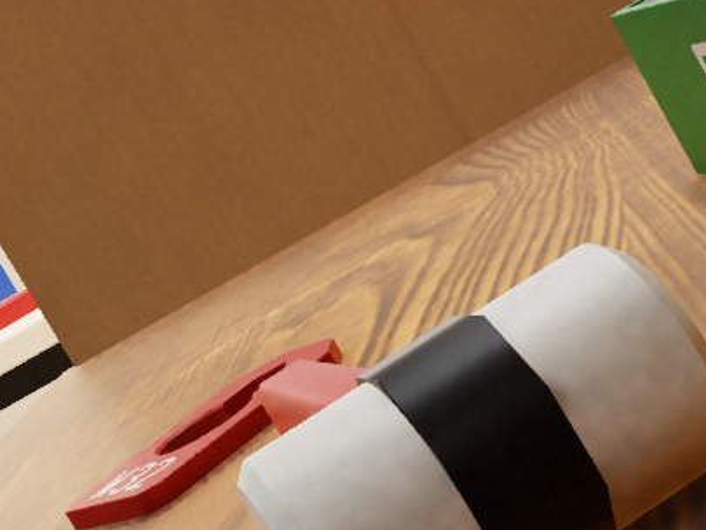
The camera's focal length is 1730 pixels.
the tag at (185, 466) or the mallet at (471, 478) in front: the mallet
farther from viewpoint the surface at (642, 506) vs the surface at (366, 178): the surface at (366, 178)
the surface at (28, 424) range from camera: 83.6 centimeters
